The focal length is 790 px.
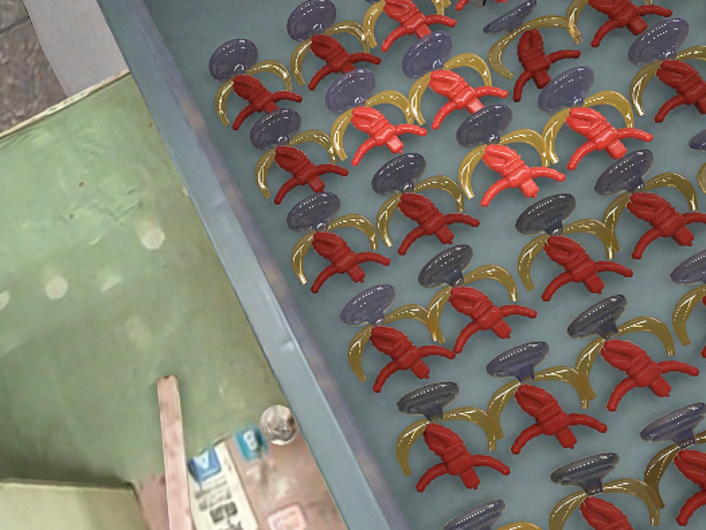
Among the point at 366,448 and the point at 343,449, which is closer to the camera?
the point at 343,449

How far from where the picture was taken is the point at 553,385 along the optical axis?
1.608 feet

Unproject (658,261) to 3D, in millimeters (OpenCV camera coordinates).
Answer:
(179, -3, 505)

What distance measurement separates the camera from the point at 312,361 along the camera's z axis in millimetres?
431

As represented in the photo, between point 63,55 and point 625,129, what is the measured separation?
0.859m

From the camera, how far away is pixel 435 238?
1.717 ft

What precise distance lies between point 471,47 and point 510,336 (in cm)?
20.6

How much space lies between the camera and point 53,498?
401mm

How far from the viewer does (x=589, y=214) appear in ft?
1.699

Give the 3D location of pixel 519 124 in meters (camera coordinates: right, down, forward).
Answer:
(0.108, -0.093, 0.540)

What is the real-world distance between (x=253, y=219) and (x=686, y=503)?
0.971 ft

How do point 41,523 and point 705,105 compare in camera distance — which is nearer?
point 41,523

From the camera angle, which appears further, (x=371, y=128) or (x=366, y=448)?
(x=371, y=128)

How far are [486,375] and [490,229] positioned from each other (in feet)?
0.306

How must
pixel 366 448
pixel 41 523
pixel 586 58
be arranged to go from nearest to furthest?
pixel 41 523 → pixel 366 448 → pixel 586 58

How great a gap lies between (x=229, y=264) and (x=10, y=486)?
158 mm

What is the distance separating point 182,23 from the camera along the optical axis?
594 mm

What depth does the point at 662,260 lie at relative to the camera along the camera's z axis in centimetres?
50.5

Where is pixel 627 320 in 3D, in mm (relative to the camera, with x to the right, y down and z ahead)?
(159, 32, 497)

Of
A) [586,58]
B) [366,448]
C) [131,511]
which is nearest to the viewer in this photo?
[366,448]

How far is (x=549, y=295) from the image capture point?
1.609 ft

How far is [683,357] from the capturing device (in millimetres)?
488

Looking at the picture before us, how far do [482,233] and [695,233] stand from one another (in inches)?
4.81
